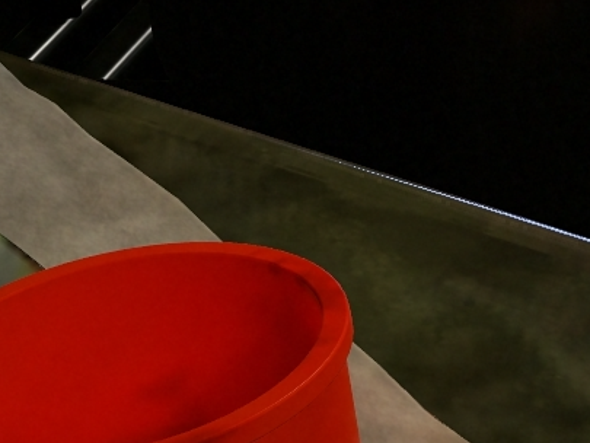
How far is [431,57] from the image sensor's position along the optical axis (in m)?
0.600

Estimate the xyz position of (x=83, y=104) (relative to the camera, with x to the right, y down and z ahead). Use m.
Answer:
(-0.034, -0.019, 0.502)

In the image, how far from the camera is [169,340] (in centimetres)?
41.0

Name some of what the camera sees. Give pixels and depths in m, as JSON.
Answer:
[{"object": "red cup", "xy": [54, 369], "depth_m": 0.409}]

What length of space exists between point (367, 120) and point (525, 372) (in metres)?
0.171

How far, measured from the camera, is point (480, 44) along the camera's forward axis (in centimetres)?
59.5

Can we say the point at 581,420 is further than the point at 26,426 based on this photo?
Yes

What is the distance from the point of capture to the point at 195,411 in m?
0.414

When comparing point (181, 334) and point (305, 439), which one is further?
point (181, 334)

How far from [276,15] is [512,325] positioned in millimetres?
167

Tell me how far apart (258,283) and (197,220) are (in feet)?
0.206

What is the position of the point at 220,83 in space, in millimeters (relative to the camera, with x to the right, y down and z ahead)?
(-15, -29, 640)

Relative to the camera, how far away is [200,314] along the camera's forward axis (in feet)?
1.335

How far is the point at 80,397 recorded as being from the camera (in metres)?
0.411

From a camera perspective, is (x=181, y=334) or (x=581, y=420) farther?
(x=581, y=420)

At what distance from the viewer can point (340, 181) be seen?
486 mm

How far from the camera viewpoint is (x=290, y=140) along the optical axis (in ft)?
2.073

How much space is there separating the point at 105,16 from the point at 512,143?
0.185 m
